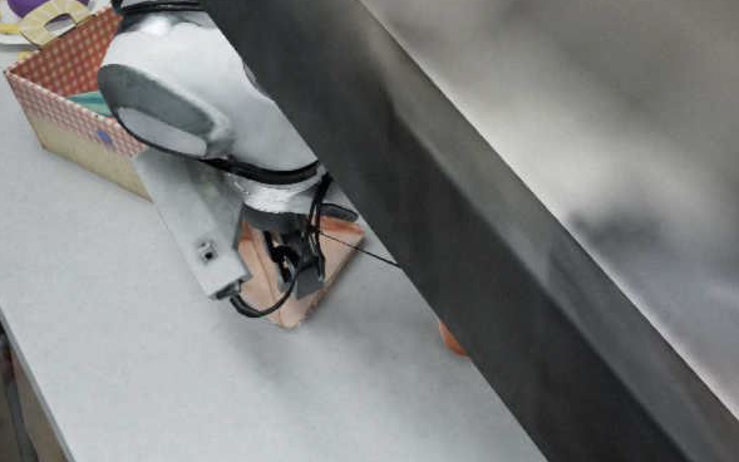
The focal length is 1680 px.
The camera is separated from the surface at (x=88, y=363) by one hundred forty-eight centimetres.
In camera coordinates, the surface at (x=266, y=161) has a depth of one hundred twenty-three centimetres.
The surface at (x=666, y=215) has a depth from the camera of fifty-five centimetres.
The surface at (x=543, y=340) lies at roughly sixty-one centimetres from the camera.
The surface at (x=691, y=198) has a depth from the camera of fifty-five centimetres.
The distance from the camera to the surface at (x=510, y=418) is one hundred forty-three centimetres.
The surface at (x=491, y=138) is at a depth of sixty-one centimetres.
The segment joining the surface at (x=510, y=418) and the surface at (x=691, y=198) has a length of ninety centimetres.
